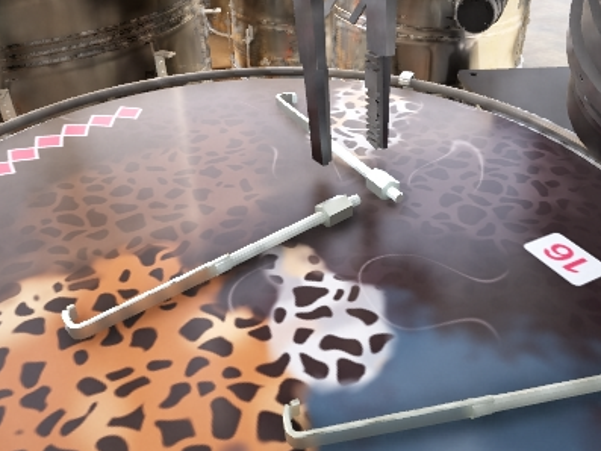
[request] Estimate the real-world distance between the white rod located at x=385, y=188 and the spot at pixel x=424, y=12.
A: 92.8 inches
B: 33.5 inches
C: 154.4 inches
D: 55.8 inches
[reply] B
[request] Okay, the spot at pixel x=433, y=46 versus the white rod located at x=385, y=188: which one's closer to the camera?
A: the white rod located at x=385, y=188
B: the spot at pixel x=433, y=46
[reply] A
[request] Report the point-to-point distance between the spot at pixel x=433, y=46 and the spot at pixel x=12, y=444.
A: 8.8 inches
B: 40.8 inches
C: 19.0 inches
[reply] B
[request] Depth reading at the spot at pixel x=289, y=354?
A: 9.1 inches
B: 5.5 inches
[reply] A
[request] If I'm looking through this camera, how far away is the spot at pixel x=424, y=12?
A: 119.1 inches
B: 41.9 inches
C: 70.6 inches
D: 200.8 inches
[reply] B
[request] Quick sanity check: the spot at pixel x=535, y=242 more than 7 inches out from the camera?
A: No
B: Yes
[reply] B
